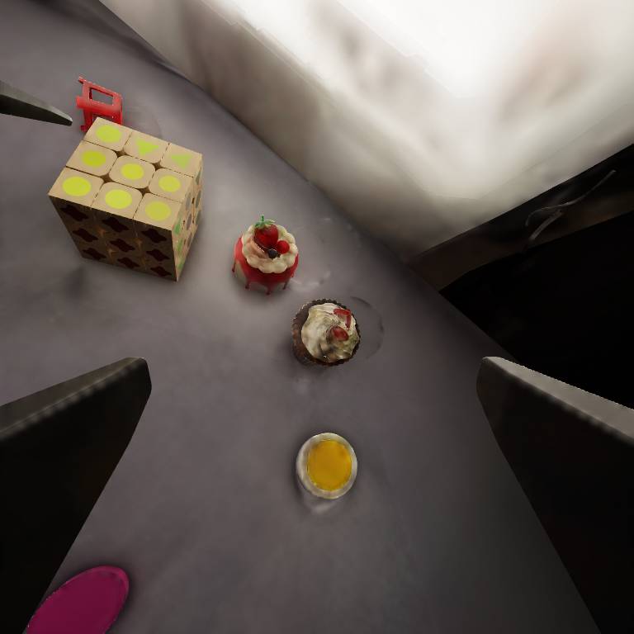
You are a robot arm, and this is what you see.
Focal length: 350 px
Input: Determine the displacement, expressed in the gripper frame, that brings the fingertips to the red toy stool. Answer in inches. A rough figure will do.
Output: 9 inches left, 4 inches up, 13 inches forward
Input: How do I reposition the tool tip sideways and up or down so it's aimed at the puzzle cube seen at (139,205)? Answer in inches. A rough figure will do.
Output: 5 inches left, 1 inch up
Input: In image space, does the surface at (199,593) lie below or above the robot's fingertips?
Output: below
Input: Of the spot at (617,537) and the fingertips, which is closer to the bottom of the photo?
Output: the spot at (617,537)
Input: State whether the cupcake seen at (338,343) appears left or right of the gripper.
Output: right
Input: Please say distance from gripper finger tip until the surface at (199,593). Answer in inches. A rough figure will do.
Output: 11 inches
